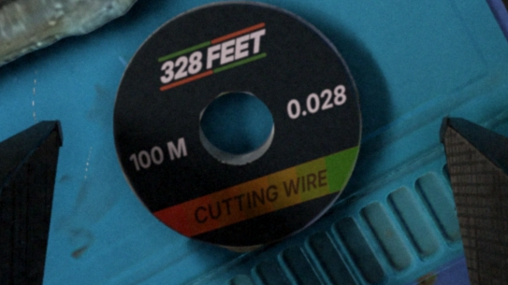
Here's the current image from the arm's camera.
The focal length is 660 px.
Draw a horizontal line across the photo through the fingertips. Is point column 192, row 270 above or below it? Below.
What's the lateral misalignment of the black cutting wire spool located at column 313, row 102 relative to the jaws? 1.1 cm right.
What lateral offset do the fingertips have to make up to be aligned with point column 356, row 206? 2.2 cm right.
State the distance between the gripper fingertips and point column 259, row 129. 2.6 cm.
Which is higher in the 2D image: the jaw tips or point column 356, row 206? The jaw tips.
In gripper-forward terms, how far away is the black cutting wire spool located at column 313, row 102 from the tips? 1.0 cm.
